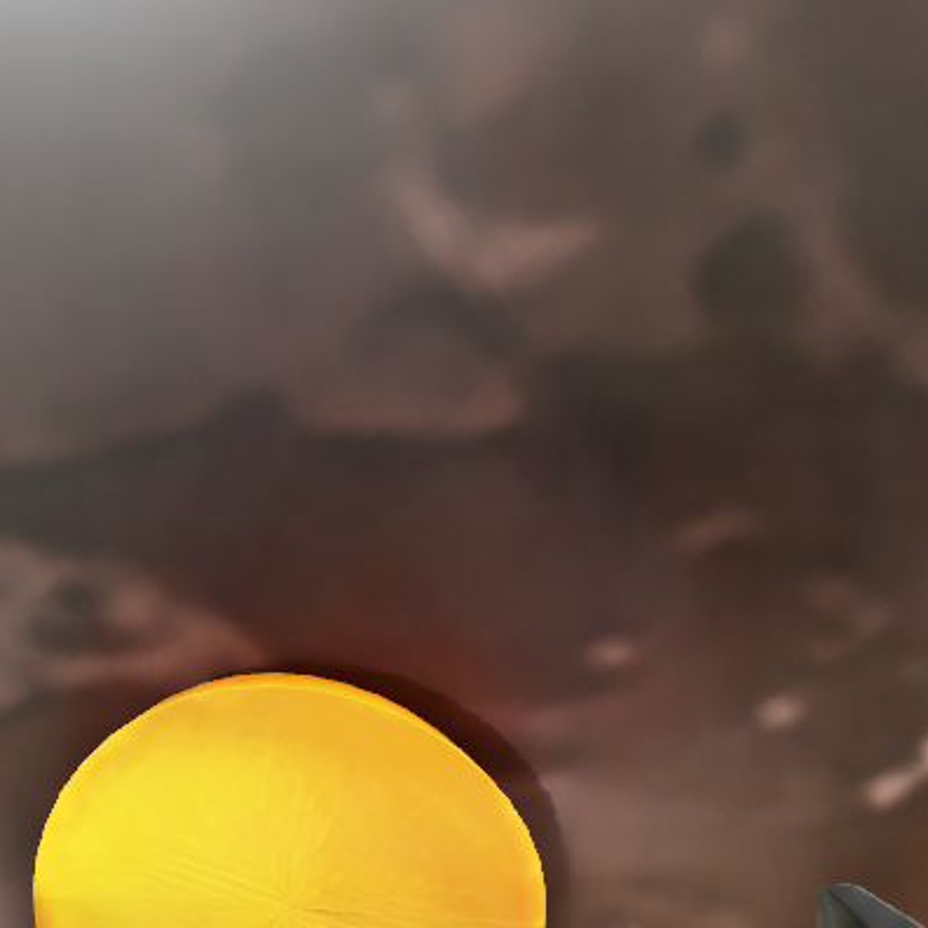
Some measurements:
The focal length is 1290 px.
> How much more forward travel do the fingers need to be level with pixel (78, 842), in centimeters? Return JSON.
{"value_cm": 0.9}
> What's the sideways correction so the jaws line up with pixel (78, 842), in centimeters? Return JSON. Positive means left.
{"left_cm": 2.7}
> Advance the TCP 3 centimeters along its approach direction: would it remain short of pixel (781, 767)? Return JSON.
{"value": false}
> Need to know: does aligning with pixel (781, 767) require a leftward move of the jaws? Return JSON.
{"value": false}
